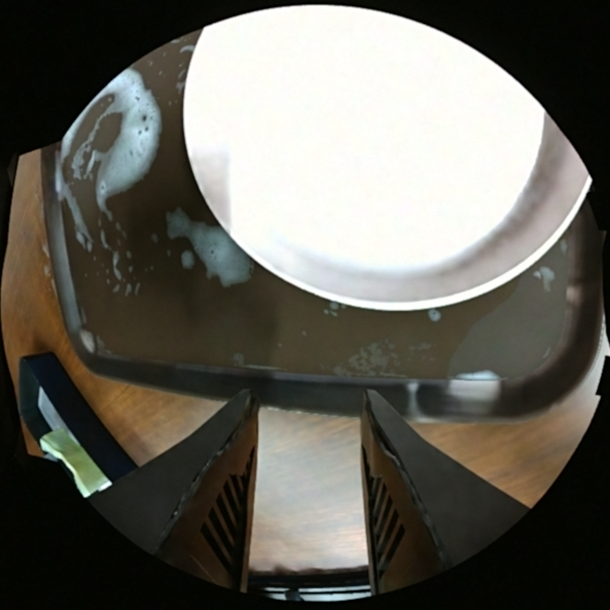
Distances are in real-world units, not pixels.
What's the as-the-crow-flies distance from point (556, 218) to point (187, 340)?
About 22.4 cm.
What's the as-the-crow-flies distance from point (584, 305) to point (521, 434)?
About 8.5 cm.
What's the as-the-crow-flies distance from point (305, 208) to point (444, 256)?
About 6.7 cm.
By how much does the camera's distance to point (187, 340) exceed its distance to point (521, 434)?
About 6.6 cm.
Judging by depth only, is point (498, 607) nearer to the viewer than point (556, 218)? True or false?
True.
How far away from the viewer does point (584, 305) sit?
About 12.1 cm.
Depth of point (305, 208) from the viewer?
About 15.2 cm.
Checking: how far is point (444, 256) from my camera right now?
About 13.3 cm.
